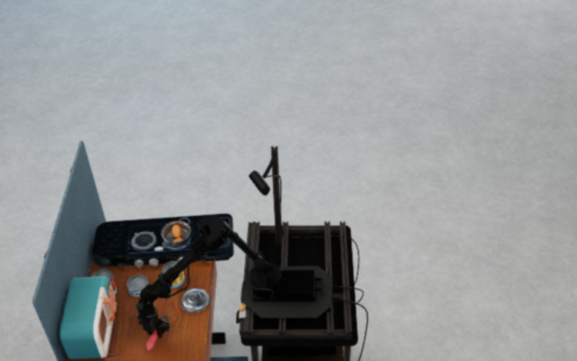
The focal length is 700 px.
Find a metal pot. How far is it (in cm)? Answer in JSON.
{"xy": [168, 237], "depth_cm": 233.6}
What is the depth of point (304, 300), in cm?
214.5
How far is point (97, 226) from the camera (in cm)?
246.5
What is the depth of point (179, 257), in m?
2.301
